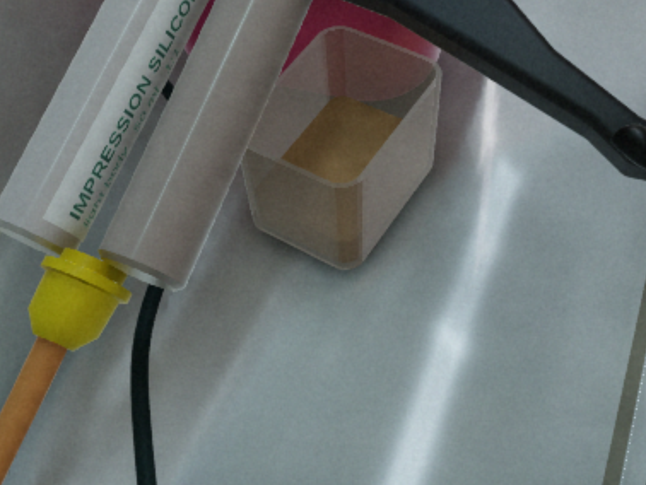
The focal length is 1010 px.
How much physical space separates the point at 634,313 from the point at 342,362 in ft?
0.26

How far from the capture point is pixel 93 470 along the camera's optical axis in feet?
0.83

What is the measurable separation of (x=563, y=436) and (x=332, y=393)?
0.191 ft

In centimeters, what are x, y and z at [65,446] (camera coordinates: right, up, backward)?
(-6.6, -5.2, -25.8)

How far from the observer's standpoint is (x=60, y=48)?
1.019 ft

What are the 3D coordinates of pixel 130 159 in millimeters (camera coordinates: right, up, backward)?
(-61, 26, -315)

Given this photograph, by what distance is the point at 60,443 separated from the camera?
25.8cm

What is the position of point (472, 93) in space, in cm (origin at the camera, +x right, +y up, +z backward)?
(4.8, 4.8, -32.5)

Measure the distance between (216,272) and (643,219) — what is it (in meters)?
0.12

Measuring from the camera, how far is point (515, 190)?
301 mm

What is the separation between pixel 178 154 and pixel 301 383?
7.2 cm

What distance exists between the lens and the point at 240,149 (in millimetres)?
240

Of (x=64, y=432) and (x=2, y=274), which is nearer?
(x=64, y=432)

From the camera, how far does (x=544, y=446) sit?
252mm

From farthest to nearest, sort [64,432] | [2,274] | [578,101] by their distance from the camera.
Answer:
[2,274], [64,432], [578,101]

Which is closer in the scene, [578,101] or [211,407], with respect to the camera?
[578,101]

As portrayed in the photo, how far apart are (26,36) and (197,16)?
6.6 cm

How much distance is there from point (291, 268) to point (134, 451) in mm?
69

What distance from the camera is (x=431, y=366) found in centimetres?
26.7

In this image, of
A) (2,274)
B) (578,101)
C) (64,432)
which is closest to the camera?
(578,101)

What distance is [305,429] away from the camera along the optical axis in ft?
0.85

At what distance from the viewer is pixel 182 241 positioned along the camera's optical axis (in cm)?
23.1
